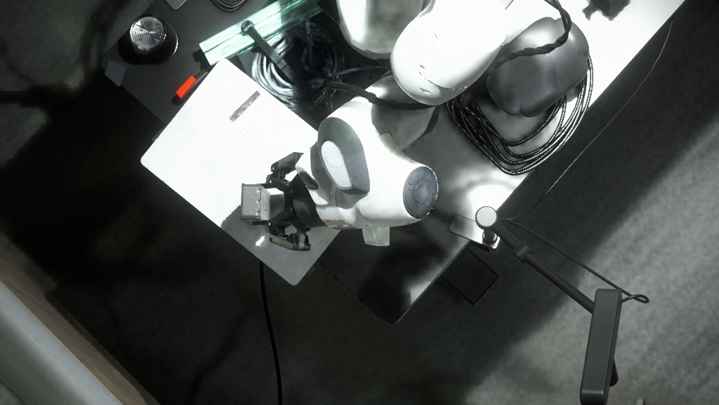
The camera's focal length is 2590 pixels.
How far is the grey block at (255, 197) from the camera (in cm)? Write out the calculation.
Actual span ~ 5.3 cm
Opposite edges: (255, 184), (255, 221)
Span in the image = 221 - 184 = 37 px
Distance = focal length * actual span / span in the image = 2590 * 5.3 / 37 = 371.0 cm
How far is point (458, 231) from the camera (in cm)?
382.2
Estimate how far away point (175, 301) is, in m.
4.746
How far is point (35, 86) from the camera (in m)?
4.833
